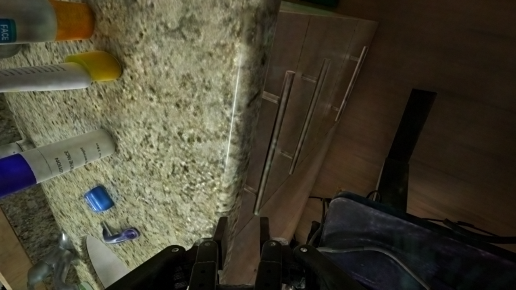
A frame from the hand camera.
> Left/right offset of the lotion bottle seen at 42,169 with respect to the end effector? Roughly is fine.
left by 21 centimeters
> To aim at the white lotion tube seen at 64,75, where should the TCP go, across and up or down? Roughly is fine.
left by 16 centimeters and up by 12 centimeters
> In this camera frame, is the purple razor seen at 123,235 above or below where the gripper is pointing, i.e. should it move up or down?
down
> Which is nearer to the fingers' tips: pixel 291,43 or pixel 202,236?
pixel 202,236
> Determine how far the end effector tips are from pixel 229,247. Roughly is fine.
12 centimeters
